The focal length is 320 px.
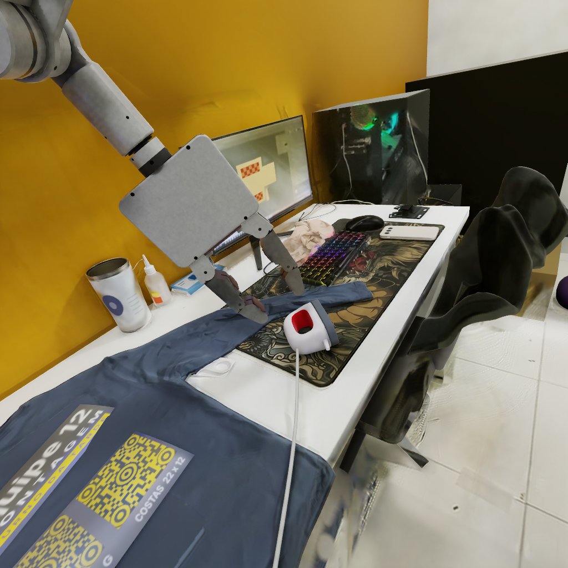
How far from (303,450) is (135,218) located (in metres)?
0.387

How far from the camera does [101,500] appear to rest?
418 millimetres

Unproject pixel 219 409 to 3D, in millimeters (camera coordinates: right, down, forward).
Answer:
(-104, 201, 514)

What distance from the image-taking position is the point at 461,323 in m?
0.585

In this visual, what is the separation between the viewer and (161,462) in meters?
0.449

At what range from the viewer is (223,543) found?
35.7cm

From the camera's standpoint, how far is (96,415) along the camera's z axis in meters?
0.549

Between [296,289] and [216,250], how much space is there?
39.5cm

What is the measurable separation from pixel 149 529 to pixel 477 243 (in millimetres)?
699

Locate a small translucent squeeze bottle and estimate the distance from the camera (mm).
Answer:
(154, 282), 821 mm

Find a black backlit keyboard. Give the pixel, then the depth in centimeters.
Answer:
(318, 277), 77.4 centimeters

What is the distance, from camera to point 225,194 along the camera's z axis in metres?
0.450

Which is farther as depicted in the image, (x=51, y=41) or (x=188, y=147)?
(x=188, y=147)

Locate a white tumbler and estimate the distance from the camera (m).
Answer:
(123, 302), 0.730 m

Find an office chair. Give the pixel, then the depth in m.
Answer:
(493, 280), 0.717 m

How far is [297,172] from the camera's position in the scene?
3.559 feet

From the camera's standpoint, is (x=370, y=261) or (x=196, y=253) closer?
(x=196, y=253)

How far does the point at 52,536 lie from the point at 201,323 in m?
0.416

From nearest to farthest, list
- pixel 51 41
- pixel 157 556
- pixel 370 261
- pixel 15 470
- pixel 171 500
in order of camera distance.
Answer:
1. pixel 51 41
2. pixel 157 556
3. pixel 171 500
4. pixel 15 470
5. pixel 370 261

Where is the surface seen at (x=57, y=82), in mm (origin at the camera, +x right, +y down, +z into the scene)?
(-259, -230, 367)

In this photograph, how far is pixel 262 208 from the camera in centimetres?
98.4
